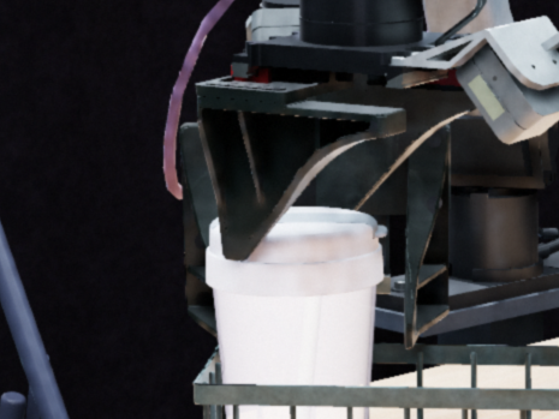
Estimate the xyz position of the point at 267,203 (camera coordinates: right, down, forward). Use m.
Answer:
(-0.006, -0.003, 1.226)

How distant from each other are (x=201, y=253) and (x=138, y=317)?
1.70 m

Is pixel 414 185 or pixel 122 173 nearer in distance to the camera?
pixel 414 185

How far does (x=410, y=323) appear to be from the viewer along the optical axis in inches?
51.33

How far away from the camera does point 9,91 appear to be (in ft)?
9.42

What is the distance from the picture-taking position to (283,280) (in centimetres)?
123.8

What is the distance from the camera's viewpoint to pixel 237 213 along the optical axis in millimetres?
1237

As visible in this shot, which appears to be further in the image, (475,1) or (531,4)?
(531,4)

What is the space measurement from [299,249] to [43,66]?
66.39 inches

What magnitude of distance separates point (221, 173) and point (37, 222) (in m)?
1.71

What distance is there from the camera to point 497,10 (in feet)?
5.72

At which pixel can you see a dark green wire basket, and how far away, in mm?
(423, 397), 1241 mm

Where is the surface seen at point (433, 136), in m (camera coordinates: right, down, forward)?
(0.078, -0.037, 1.349)

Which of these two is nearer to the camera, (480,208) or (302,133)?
(302,133)

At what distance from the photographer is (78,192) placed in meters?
2.96

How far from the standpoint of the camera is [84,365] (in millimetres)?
3007

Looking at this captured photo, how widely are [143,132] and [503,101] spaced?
189.4 centimetres

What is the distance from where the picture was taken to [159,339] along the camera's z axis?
10.125 feet
